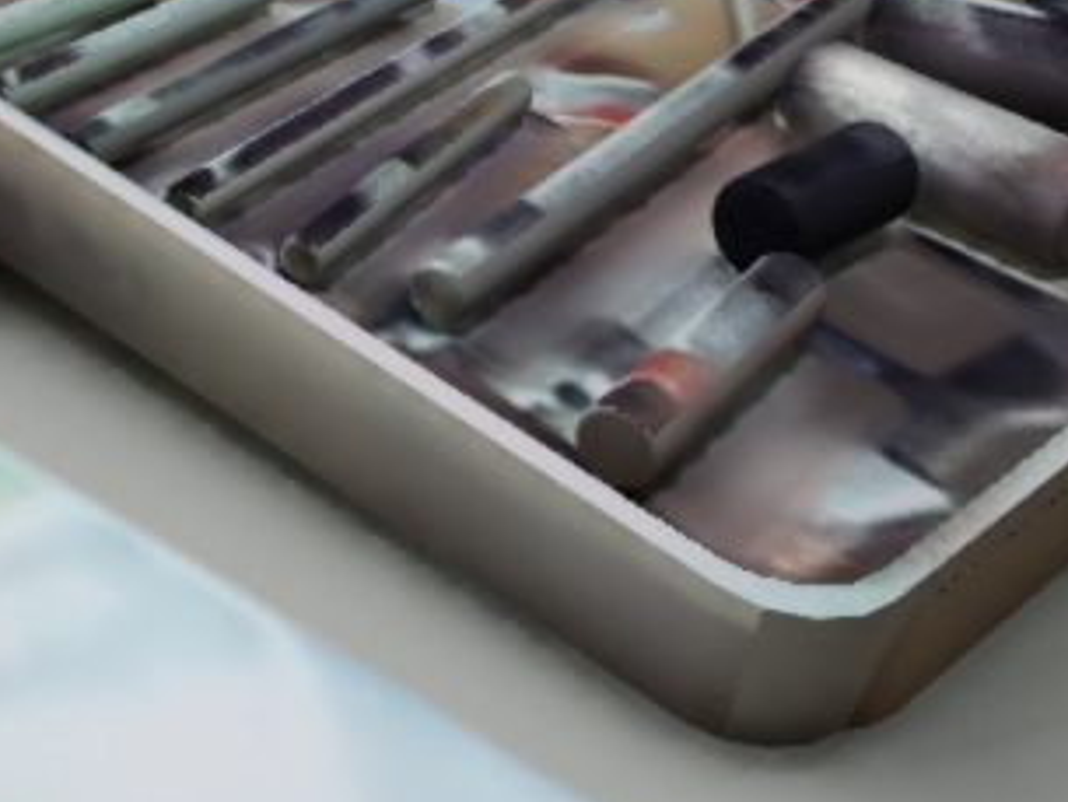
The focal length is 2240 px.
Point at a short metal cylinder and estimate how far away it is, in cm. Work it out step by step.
Location: (670, 411)
Edges: (672, 334), (731, 402)
Size in pixels = √((731 − 672)² + (402 − 334)²) = 90 px
Actual size ≈ 1.6 cm
Depth = focal length × actual size ÷ size in pixels = 2240 × 1.6 ÷ 90 = 39.8 cm
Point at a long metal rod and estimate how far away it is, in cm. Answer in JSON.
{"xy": [523, 225], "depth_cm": 43.2}
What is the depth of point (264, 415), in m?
0.42
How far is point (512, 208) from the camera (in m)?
0.44
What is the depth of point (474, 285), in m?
0.42
